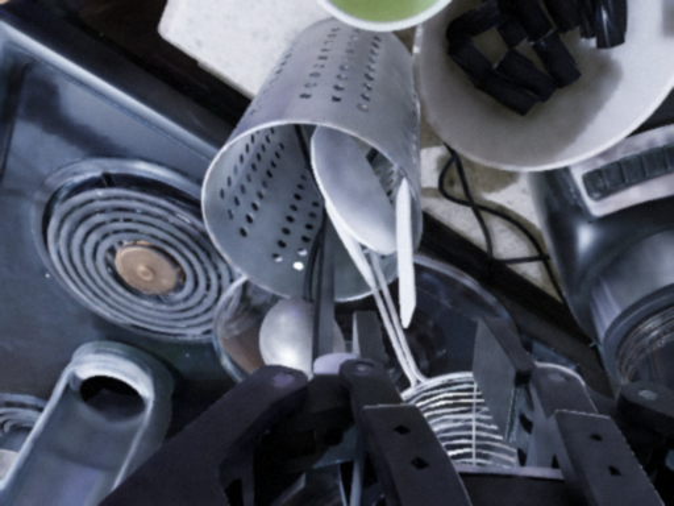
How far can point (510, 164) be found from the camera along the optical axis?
1.131 ft

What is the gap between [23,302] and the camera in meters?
0.561

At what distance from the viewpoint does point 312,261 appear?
12.45 inches

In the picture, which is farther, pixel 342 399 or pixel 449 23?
pixel 449 23

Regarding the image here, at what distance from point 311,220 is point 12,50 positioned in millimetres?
247

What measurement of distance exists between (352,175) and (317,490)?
59.9 cm

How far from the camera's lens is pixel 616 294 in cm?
33.9

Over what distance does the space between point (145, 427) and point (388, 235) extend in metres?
0.427

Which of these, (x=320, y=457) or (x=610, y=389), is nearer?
(x=320, y=457)

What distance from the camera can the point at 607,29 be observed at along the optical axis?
325 millimetres

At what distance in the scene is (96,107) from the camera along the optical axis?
15.49 inches

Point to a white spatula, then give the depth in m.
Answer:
(403, 291), 0.245 m

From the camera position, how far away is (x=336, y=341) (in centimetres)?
29.2

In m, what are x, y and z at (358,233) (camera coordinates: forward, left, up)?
(0.271, -0.012, 0.010)

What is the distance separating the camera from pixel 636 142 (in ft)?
1.090

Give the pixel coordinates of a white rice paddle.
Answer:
[366,198]

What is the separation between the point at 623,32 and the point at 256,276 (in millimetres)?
282

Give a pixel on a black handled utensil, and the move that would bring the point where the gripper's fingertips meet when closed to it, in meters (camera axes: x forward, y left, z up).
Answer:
[324,340], offset (0.089, 0.036, -0.015)

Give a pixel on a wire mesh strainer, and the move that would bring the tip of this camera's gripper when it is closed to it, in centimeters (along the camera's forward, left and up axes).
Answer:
(412, 390), offset (9.8, -1.1, -4.3)

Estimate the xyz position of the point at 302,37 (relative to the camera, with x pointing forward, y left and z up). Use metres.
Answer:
(0.355, 0.025, 0.152)

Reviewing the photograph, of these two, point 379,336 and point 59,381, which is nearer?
point 379,336
